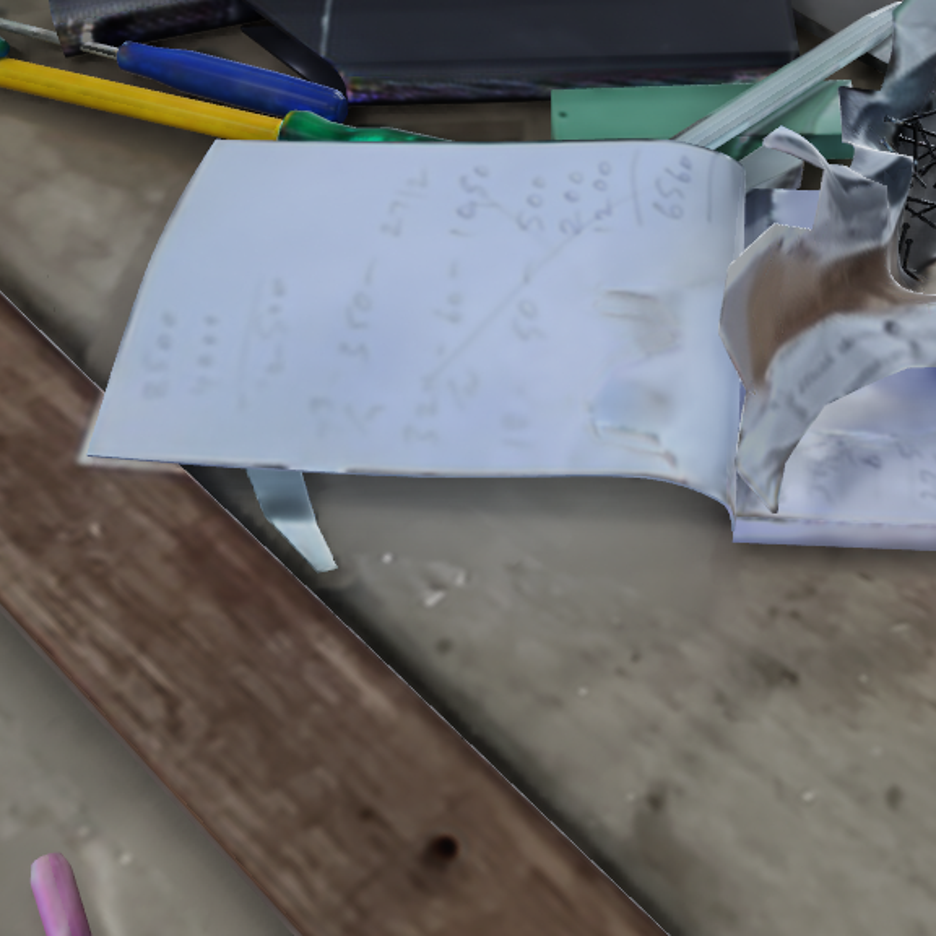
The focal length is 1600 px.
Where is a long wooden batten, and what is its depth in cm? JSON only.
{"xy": [296, 798], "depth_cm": 31.6}
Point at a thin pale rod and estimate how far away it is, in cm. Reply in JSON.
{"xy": [762, 104], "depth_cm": 43.3}
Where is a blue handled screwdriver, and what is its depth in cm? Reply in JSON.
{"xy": [143, 64], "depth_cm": 45.4}
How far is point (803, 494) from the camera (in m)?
0.364
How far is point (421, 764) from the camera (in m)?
0.321
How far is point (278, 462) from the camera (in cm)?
36.0
